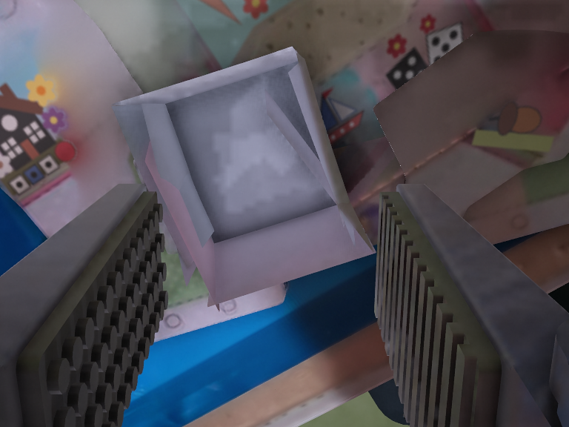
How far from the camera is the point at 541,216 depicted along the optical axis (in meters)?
0.219

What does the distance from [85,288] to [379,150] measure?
0.160 m

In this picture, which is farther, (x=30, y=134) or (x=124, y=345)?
(x=30, y=134)

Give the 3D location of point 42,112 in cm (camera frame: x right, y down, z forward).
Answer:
(-8.0, -3.3, 21.3)

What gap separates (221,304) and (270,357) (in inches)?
1.20

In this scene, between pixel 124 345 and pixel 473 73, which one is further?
pixel 473 73

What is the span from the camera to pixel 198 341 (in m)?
0.239

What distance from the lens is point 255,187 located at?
213mm

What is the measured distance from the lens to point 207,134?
0.688 feet

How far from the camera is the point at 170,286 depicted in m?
0.228

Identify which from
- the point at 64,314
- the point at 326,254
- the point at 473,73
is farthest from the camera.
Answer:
the point at 473,73

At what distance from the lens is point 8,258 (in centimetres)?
22.8

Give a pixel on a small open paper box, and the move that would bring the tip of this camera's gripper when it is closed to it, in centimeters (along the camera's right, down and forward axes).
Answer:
(253, 199), offset (-0.8, -1.1, 10.7)

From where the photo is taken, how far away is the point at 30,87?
0.211 metres

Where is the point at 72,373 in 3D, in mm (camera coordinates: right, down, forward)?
(-21, 16, 64)

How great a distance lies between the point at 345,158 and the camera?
0.716 ft

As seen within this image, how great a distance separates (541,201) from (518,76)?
0.043 m

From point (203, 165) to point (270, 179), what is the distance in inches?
0.89
